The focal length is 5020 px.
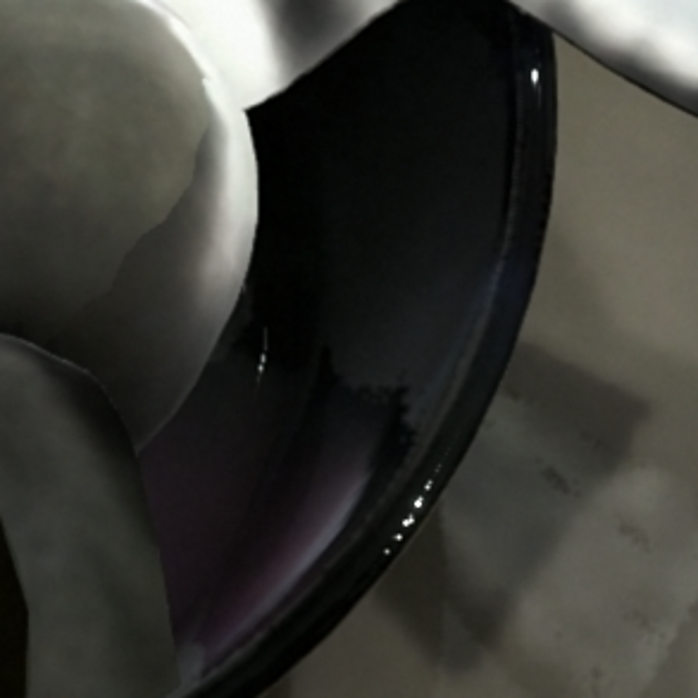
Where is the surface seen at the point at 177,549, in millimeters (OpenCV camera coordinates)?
(-17, 20, 504)

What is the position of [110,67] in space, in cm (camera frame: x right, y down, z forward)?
(-2.2, -2.6, 47.2)

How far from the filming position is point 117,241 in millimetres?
466

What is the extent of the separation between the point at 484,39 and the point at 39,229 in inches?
2.07

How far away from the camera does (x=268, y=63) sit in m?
0.487

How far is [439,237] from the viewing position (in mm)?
489

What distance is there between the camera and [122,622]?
0.440 meters

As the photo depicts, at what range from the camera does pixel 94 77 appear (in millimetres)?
470

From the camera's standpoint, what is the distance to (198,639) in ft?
1.604

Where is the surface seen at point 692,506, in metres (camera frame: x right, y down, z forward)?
(0.035, 0.016, 0.519)

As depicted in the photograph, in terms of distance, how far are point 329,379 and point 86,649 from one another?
7.4 centimetres

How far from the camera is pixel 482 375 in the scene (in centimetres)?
46.4

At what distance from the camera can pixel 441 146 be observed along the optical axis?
1.622 ft

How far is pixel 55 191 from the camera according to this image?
464mm
